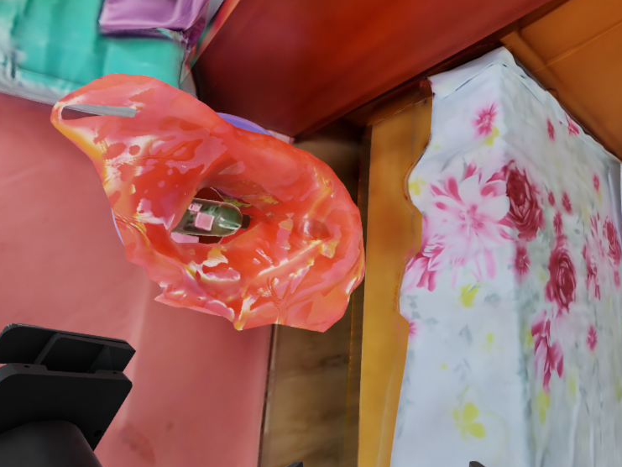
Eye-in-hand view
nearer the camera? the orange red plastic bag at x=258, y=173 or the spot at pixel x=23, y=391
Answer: The spot at pixel x=23, y=391, by the look of it.
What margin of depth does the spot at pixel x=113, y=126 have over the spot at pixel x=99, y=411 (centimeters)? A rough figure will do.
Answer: The spot at pixel x=113, y=126 is 21cm farther back.
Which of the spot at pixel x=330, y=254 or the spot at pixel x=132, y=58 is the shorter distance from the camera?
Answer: The spot at pixel x=330, y=254 is closer.
